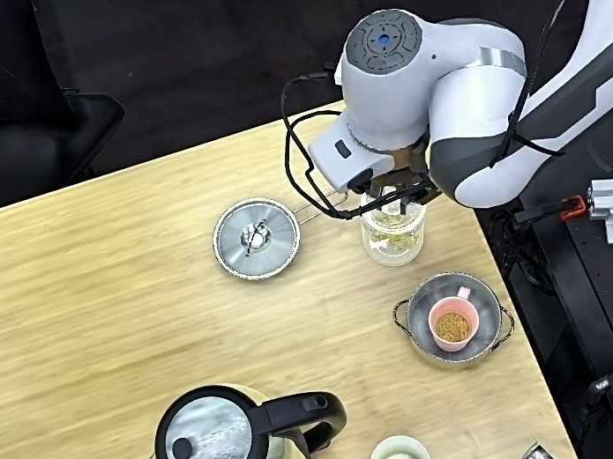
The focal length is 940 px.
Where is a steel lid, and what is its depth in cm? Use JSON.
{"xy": [257, 229], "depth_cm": 127.5}
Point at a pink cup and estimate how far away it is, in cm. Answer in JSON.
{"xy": [457, 304], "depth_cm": 120.2}
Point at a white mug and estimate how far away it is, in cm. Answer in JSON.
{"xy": [402, 455], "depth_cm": 118.6}
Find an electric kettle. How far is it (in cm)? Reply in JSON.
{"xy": [254, 455], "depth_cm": 97.4}
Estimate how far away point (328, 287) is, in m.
1.28
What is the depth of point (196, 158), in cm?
136.8
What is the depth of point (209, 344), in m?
1.27
